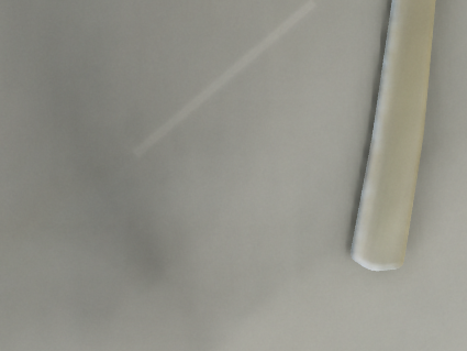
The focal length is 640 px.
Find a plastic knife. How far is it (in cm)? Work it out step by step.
Pixel: (415, 35)
Edge pixels: (376, 106), (425, 113)
Size in the image = sqrt((425 - 376)^2 + (113 - 106)^2) = 49 px
Physical size ≈ 1.1 cm
Depth = focal length * physical size / size in the image = 640 * 1.1 / 49 = 14.4 cm
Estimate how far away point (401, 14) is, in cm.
13.7
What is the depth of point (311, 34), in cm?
14.1
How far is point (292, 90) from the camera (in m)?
0.142
